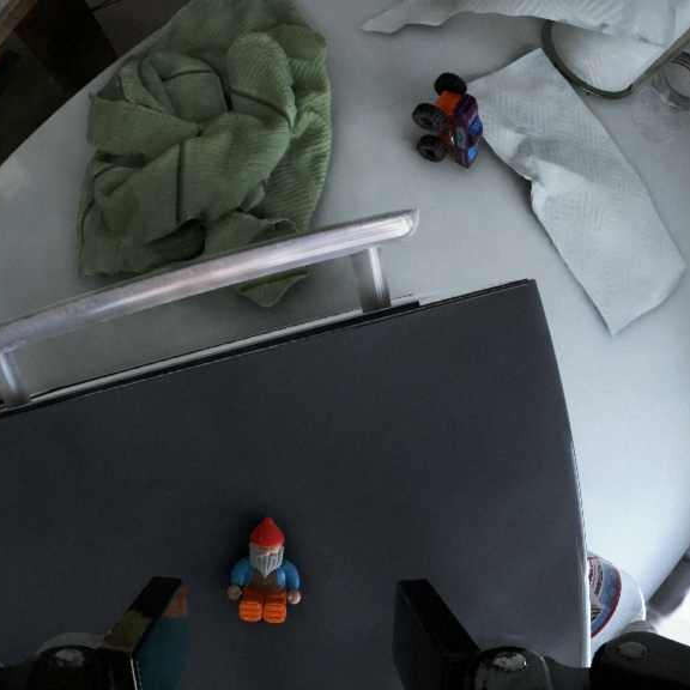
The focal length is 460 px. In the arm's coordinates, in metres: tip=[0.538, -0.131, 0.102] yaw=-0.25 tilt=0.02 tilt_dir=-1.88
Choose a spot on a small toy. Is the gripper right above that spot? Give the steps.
Small toy: pixel (277, 570)
Where the gripper would land: (292, 534)
Error right in the image ≈ -0.005 m
Error up in the image ≈ -0.012 m
Image right, in the arm's axes = (cos(yaw), sin(yaw)) = (cos(-0.25), sin(-0.25)) = (0.969, -0.247)
Image up, in the arm's axes = (-sin(yaw), cos(yaw)) = (0.247, 0.969)
Move = error right · image right + error up · image up = -0.005 · (0.969, -0.247) + (-0.012) · (0.247, 0.969) = (-0.008, -0.010) m
Goal = tip + move = (0.538, -0.131) + (-0.008, -0.010) = (0.530, -0.141) m
Length of the move = √((-0.008)² + (-0.010)²) = 0.013 m
Lined up (within 0.02 m)? 0.013 < 0.02, so yes
